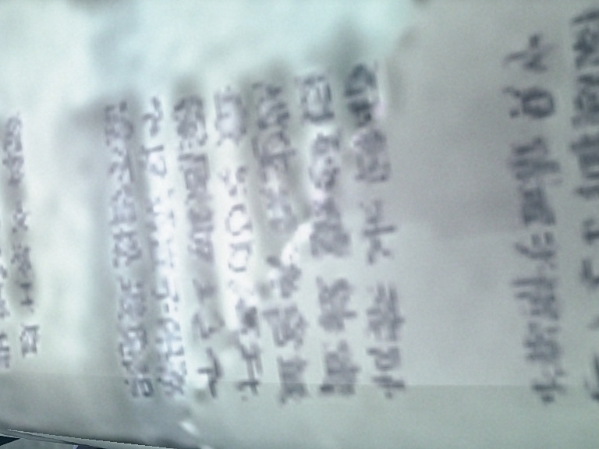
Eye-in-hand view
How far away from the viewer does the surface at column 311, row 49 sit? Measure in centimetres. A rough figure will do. 8
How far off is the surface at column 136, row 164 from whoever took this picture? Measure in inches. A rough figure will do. 3
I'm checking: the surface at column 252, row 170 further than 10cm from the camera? No.
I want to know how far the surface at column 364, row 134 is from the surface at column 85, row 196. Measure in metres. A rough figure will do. 0.03
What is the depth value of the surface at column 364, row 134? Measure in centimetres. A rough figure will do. 8
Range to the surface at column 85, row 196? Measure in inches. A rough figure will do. 4
